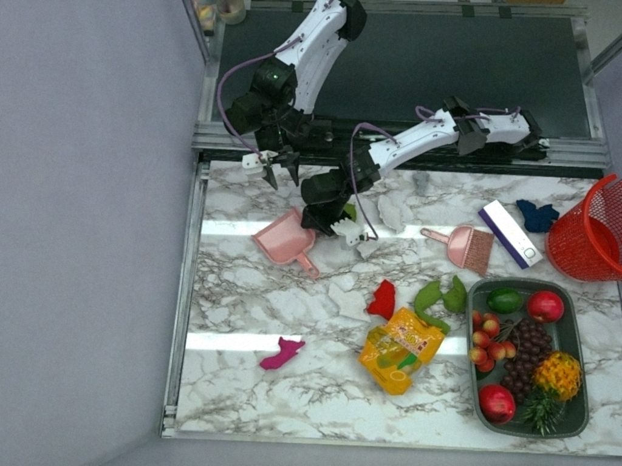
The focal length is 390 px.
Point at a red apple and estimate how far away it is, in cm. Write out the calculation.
Location: (546, 312)
Endpoints: (545, 291), (545, 323)
Size in the image = 323 - 291 = 32 px
True size ≈ 7.8 cm
Depth = focal length * true size / size in the image = 390 * 7.8 / 32 = 95.1 cm
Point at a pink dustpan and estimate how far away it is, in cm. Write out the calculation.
Location: (281, 232)
Endpoints: (275, 263), (315, 232)
Size in the image = sqrt((315 - 275)^2 + (263 - 232)^2) = 51 px
True size ≈ 13.1 cm
Depth = focal length * true size / size in the image = 390 * 13.1 / 51 = 100.2 cm
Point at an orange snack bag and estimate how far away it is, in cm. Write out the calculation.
Location: (401, 360)
Endpoints: (374, 377), (421, 319)
Size in the image = sqrt((421 - 374)^2 + (377 - 319)^2) = 75 px
True size ≈ 17.8 cm
Depth = focal length * true size / size in the image = 390 * 17.8 / 75 = 92.6 cm
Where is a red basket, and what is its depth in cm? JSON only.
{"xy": [579, 236], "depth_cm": 88.5}
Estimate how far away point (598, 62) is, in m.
1.200
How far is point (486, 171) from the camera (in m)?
1.127
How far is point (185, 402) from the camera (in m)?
0.940
